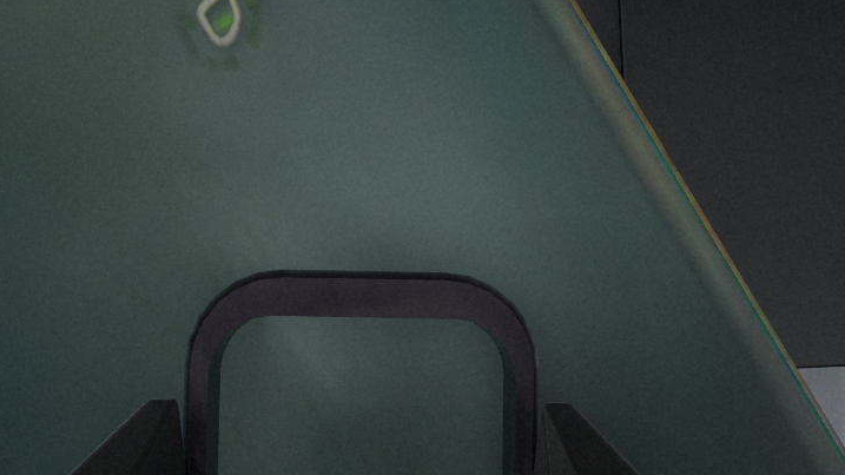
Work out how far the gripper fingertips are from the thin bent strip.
61 millimeters
